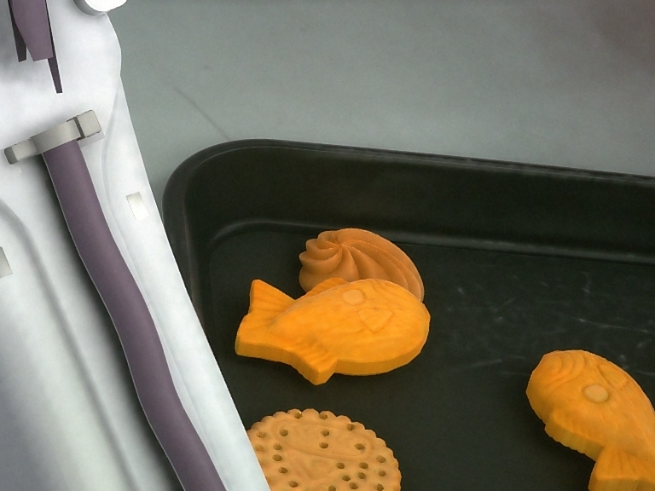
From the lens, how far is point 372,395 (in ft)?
3.207

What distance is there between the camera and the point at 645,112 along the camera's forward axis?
1.130m

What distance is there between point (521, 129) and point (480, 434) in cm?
16.7

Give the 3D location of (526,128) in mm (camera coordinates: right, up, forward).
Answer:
(69, 40, 1108)

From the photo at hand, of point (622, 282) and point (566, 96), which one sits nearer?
point (622, 282)

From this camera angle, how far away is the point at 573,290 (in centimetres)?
103.9

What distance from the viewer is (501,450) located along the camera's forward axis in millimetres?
969

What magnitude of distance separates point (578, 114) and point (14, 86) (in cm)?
55.8

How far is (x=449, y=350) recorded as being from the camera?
100.2 centimetres

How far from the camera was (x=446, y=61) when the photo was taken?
1131mm

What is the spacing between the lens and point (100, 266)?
577mm

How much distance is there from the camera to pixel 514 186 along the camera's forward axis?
3.424 ft

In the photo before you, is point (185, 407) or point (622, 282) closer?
point (185, 407)

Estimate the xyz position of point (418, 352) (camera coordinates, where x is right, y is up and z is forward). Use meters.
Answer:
(0.028, -0.033, 0.983)

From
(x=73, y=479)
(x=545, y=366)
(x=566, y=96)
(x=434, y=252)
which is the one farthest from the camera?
(x=566, y=96)

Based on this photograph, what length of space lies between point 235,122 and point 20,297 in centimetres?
50.5

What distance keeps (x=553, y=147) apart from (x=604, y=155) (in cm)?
1.8
